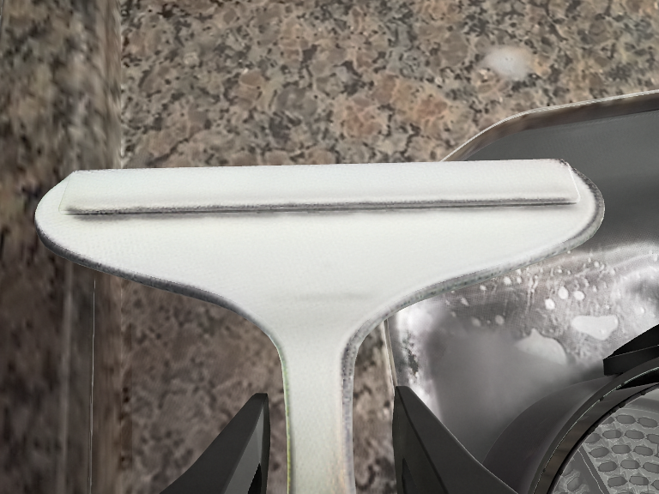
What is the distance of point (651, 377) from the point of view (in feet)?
0.960

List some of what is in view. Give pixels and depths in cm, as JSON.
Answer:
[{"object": "steel sink", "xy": [554, 116], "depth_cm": 21.8}, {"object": "white squeegee", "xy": [297, 269], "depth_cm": 11.0}]

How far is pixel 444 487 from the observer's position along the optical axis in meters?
0.066

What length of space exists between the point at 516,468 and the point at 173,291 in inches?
7.92

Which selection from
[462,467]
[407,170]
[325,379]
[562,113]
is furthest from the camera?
[562,113]

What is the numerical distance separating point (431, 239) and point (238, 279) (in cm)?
4.5

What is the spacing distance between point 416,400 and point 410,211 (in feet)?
0.144

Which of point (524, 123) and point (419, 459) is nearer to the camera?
point (419, 459)

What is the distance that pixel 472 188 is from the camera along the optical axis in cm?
11.7

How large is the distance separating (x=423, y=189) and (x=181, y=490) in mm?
81

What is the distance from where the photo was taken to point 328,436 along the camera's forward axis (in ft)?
0.310

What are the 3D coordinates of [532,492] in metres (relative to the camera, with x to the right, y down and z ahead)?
(0.084, 0.102, 0.201)

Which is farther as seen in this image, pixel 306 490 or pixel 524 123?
pixel 524 123

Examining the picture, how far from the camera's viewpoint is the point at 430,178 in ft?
0.391

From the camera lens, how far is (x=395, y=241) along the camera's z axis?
11.3 centimetres

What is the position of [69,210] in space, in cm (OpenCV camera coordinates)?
(-6.3, -0.9, 11.7)

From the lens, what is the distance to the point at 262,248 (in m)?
0.113

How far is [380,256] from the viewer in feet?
0.364
